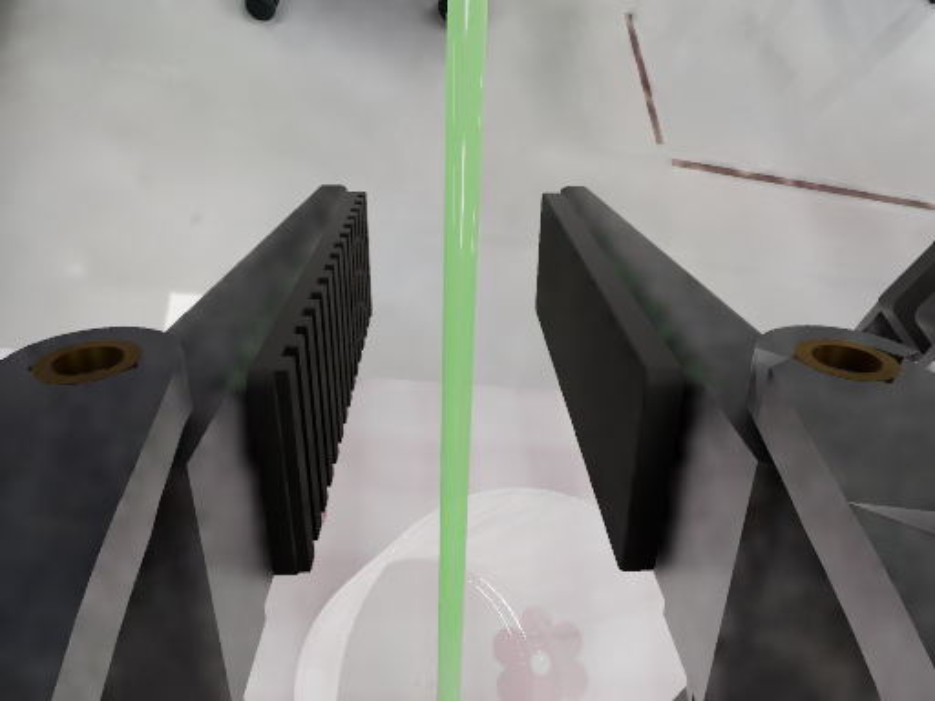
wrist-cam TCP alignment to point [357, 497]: Left by 32 mm, then down by 112 mm
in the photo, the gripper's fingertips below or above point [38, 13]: Below
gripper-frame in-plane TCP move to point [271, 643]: Left by 56 mm, then down by 136 mm
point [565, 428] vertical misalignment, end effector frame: Down by 112 mm
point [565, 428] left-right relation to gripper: Right
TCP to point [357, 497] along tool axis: 85 mm
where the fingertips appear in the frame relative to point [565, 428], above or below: Above
